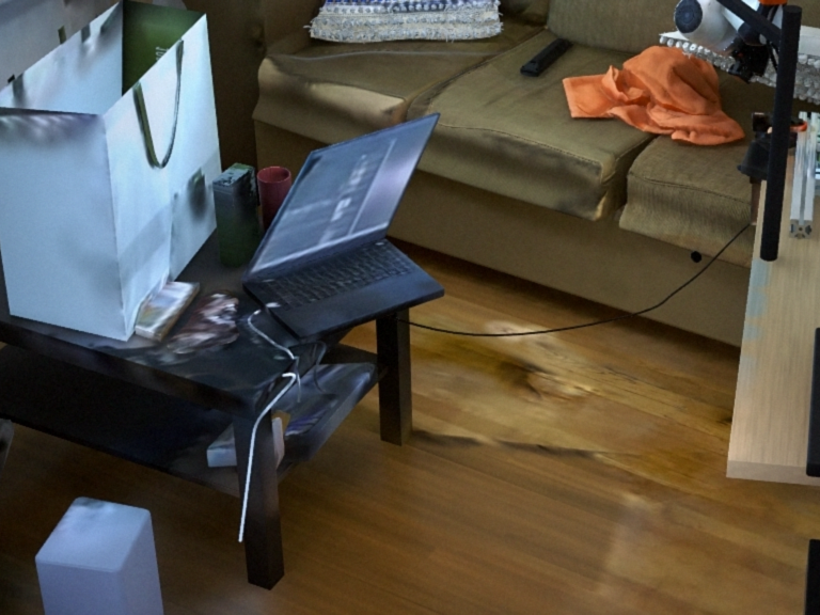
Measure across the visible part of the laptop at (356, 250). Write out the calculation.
Actual span ≈ 34.4 cm
Opposite edges: (324, 147), (378, 319)
Apparent span = √((378 - 324)² + (319 - 147)²) = 180 px
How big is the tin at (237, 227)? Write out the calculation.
Actual span ≈ 19.8 cm
Opposite edges: (232, 165), (241, 266)
Apparent span = √((241 - 232)² + (266 - 165)²) = 101 px
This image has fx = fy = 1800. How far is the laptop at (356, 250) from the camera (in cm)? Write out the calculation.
Distance from the camera = focal length × actual span / apparent span = 1800 × 34.4 / 180 = 344.0 cm
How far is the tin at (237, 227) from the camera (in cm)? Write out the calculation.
Distance from the camera = focal length × actual span / apparent span = 1800 × 19.8 / 101 = 352.9 cm
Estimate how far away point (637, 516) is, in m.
3.586
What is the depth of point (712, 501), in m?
3.629
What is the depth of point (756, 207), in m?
3.476
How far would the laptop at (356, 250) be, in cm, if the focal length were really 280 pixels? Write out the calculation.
Distance from the camera = focal length × actual span / apparent span = 280 × 34.4 / 180 = 53.5 cm
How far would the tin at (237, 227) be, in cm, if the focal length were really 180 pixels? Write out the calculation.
Distance from the camera = focal length × actual span / apparent span = 180 × 19.8 / 101 = 35.3 cm
